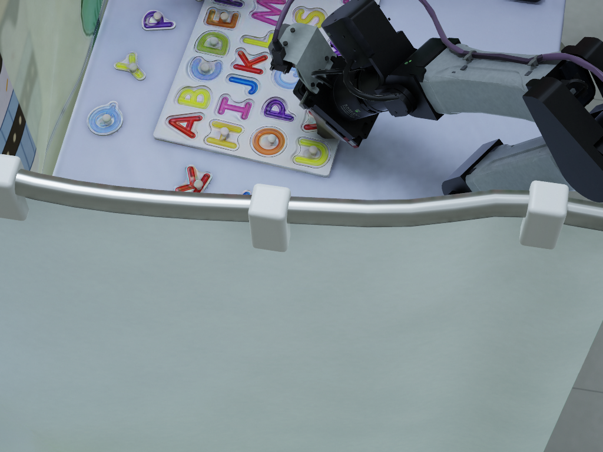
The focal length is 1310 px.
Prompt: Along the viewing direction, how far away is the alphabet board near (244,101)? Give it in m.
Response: 1.66

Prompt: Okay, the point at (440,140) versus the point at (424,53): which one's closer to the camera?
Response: point at (424,53)

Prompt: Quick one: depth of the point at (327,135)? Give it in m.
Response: 1.61

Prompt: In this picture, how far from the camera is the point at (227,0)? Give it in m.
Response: 1.73

